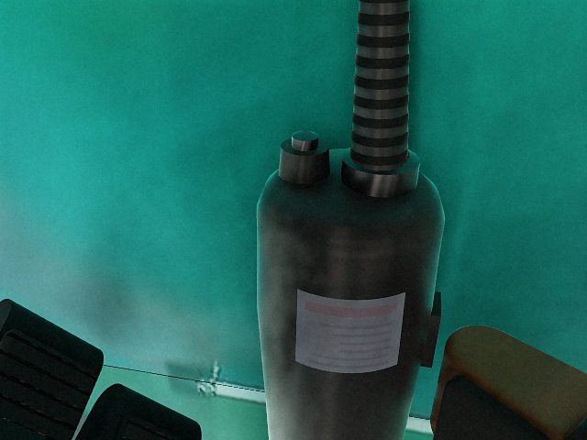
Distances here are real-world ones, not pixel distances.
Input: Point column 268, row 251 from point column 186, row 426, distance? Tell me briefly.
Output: 55 mm
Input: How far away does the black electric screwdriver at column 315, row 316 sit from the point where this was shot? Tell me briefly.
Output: Estimated at 101 mm.
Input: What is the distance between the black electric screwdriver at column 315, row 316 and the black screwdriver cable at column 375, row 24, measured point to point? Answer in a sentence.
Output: That's roughly 50 mm.
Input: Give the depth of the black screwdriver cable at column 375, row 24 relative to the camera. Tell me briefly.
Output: 87 mm, roughly.
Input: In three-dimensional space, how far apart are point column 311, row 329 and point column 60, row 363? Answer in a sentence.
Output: My estimate is 50 mm.
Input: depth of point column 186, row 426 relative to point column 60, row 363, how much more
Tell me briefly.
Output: 20 mm, approximately.
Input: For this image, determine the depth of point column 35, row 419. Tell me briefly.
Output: 106 mm.
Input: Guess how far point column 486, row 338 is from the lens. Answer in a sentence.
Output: It's roughly 114 mm from the lens.
